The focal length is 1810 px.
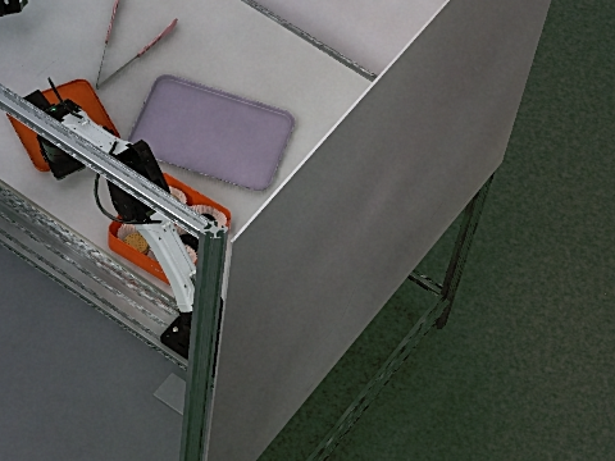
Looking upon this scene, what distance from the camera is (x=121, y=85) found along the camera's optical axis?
3849 mm

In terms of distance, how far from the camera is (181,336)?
349.7cm

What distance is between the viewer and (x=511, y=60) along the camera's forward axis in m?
3.46

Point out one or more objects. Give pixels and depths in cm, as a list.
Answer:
- purple tray [210,145]: 378.3 cm

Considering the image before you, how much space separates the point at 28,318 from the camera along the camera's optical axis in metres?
3.54

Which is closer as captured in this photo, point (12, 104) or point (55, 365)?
point (12, 104)

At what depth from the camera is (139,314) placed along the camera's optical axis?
3.53 meters

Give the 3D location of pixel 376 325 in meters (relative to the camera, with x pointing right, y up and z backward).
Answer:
(0.169, -0.235, -4.472)

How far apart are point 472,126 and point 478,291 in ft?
3.76

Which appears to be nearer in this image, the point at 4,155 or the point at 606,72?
the point at 4,155

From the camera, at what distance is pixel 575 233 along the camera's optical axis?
4685mm

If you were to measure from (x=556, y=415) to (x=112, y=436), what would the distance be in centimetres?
137.4

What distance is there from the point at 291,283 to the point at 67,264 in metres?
0.76

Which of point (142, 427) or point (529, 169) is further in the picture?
point (529, 169)

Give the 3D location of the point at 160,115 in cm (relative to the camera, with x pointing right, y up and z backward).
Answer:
(-30.9, 24.1, -381.2)

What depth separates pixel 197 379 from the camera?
2860mm

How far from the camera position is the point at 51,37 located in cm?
390.1

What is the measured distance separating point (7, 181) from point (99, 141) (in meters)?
0.41
